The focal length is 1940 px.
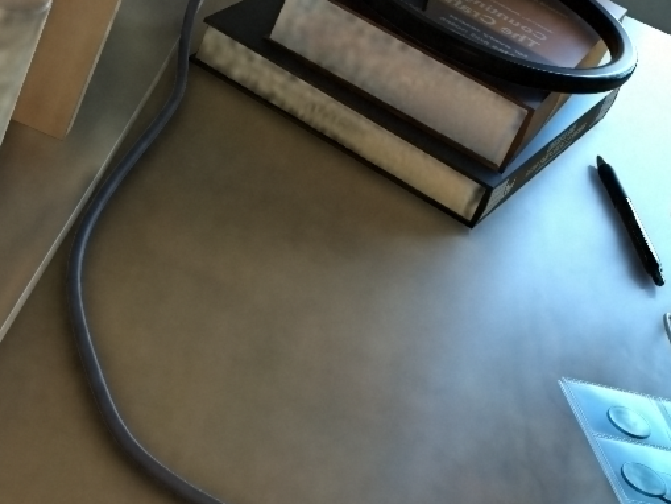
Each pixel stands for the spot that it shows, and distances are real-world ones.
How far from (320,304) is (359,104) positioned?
0.592 ft

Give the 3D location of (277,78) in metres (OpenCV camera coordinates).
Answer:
(-0.033, -0.099, 1.107)

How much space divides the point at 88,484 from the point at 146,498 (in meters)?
0.024

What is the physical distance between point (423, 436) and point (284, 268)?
0.416 feet

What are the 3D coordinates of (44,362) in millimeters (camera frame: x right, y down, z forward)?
(-123, 47, 821)

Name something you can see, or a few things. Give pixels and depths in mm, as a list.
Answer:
- pen (608, 181): 1205 mm
- book (404, 143): 1089 mm

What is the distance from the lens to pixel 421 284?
3.317 feet

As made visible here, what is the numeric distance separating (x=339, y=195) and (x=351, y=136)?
0.056 metres

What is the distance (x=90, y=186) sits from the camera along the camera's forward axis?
92.4cm

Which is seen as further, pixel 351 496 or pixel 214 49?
pixel 214 49

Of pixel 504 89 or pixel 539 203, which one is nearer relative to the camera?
pixel 504 89

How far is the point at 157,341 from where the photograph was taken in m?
0.868

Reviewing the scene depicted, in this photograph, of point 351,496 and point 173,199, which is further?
point 173,199

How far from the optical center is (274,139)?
108.4 centimetres

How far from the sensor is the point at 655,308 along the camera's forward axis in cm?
109.8

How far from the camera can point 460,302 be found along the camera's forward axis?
1.012 metres

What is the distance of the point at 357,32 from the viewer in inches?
43.13

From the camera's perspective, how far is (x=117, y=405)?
81.6 centimetres
